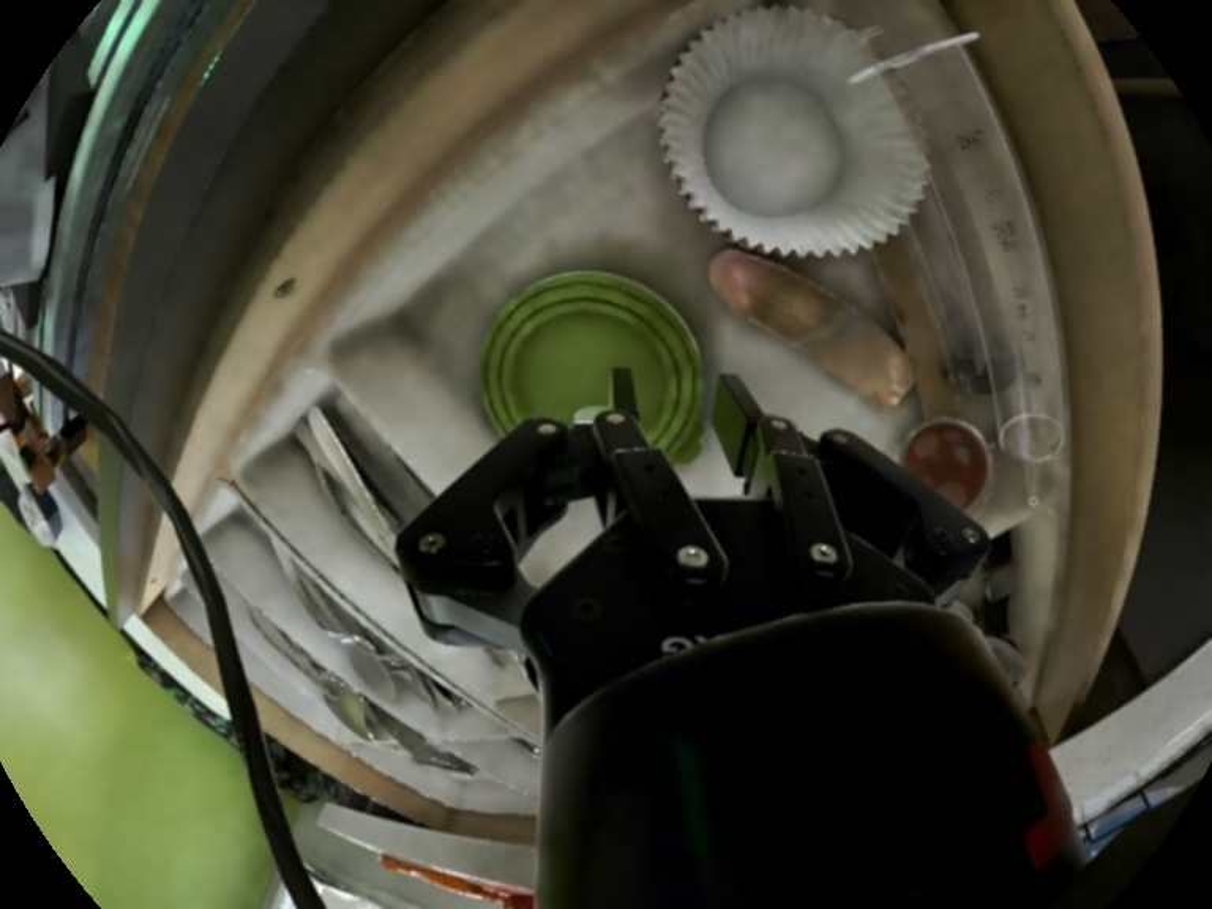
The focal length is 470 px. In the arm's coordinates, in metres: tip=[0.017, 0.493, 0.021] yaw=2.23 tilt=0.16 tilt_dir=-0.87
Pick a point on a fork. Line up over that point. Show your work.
Fork: pixel (327, 442)
Where the gripper would land: (672, 381)
Error right in the picture ≈ -0.170 m
Error up in the picture ≈ -0.045 m
Picture right, in the arm's axes = (cos(yaw), sin(yaw)) = (cos(2.23), sin(2.23)) = (-0.612, 0.790)
Picture up, in the arm's axes = (-sin(yaw), cos(yaw)) = (-0.790, -0.612)
Move = error right * picture right + error up * picture up = -0.170 * (-0.612, 0.790) + (-0.045) * (-0.790, -0.612) = (0.140, -0.107) m
Goal = tip + move = (0.017, 0.493) + (0.140, -0.107) = (0.157, 0.386) m
Length of the move = sqrt(0.140^2 + (-0.107)^2) = 0.176 m
Lined up before moving (within 0.02 m)? 0.176 >= 0.02, so no
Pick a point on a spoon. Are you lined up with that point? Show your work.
Spoon: pixel (374, 676)
Where the gripper would land: (672, 381)
Error right in the picture ≈ -0.204 m
Error up in the picture ≈ -0.266 m
Picture right, in the arm's axes = (cos(yaw), sin(yaw)) = (cos(2.23), sin(2.23)) = (-0.612, 0.790)
Picture up, in the arm's axes = (-sin(yaw), cos(yaw)) = (-0.790, -0.612)
Move = error right * picture right + error up * picture up = -0.204 * (-0.612, 0.790) + (-0.266) * (-0.790, -0.612) = (0.335, 0.002) m
Goal = tip + move = (0.017, 0.493) + (0.335, 0.002) = (0.352, 0.495) m
Length of the move = sqrt(0.335^2 + 0.002^2) = 0.335 m
Lined up (within 0.02 m)? 0.335 >= 0.02, so no
